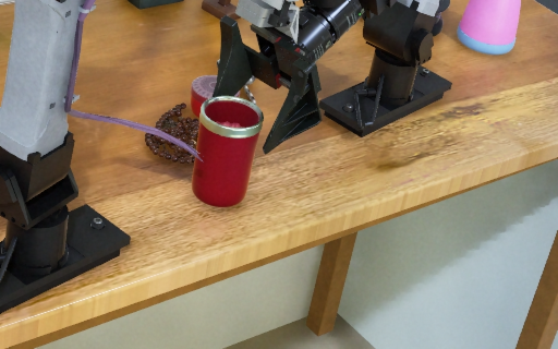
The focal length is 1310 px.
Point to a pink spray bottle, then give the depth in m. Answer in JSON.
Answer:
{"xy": [485, 19], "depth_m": 1.980}

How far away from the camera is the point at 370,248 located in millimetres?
2737

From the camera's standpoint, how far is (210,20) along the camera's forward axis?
1947mm

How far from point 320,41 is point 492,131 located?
386mm

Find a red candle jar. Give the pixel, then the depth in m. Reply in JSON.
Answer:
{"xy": [231, 149], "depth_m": 1.503}

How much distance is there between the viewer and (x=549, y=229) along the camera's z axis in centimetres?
232.9

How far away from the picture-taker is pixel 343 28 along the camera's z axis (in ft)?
5.101

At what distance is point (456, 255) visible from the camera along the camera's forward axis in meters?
2.536

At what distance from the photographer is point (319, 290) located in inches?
108.41

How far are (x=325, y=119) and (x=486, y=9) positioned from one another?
0.370 meters

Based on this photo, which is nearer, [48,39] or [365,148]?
[48,39]

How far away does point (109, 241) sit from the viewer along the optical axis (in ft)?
4.676

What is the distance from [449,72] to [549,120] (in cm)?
16.8

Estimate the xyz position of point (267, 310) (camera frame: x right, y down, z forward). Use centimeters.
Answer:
(-2.4, 28.4, 274.4)

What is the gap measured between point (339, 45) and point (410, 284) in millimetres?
842

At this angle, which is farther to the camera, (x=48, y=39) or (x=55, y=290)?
(x=55, y=290)

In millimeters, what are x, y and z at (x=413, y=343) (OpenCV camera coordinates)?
(277, 346, 2697)

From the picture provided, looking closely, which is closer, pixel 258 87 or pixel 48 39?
pixel 48 39

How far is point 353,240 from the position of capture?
2684 mm
